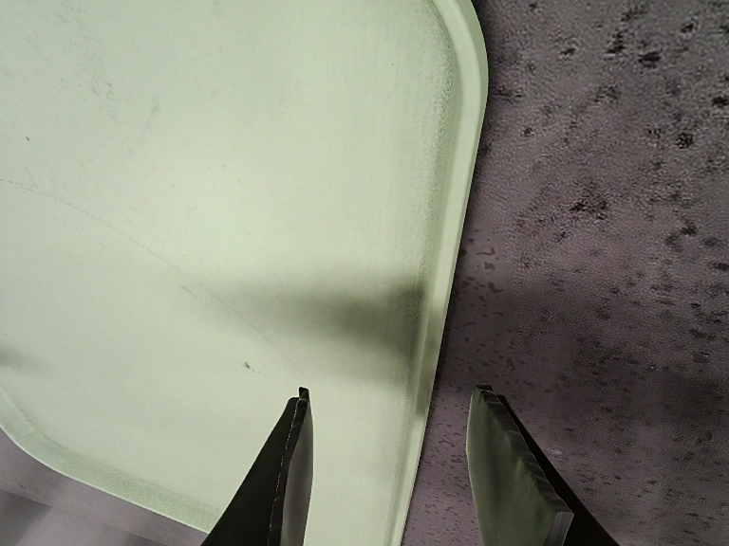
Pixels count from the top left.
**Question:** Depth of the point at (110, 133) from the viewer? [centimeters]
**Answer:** About 16.7 cm

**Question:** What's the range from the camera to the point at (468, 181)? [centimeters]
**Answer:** About 12.3 cm

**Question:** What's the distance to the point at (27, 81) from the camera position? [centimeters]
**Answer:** About 16.5 cm

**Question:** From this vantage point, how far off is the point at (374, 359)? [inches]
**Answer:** About 7.9 in

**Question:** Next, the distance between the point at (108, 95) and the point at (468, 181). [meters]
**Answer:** About 0.099 m

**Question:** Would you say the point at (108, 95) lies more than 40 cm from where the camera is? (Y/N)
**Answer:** N

